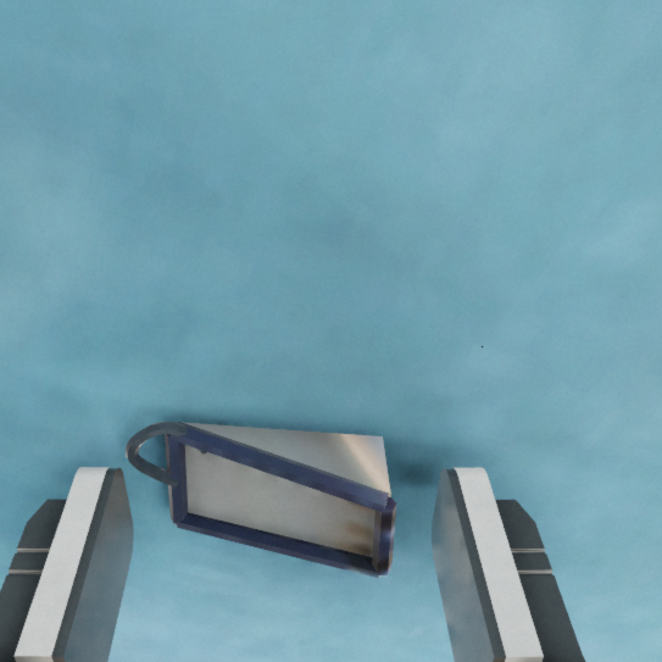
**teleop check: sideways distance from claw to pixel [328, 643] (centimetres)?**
right 1.1

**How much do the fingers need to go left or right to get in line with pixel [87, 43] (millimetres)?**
left 25

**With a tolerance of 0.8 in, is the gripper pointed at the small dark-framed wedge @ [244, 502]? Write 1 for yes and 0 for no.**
1

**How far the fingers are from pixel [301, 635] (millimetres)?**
59

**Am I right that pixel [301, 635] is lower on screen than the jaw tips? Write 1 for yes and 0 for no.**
1

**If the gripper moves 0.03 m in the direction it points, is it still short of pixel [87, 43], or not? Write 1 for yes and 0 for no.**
0

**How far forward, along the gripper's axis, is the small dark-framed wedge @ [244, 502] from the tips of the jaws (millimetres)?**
6

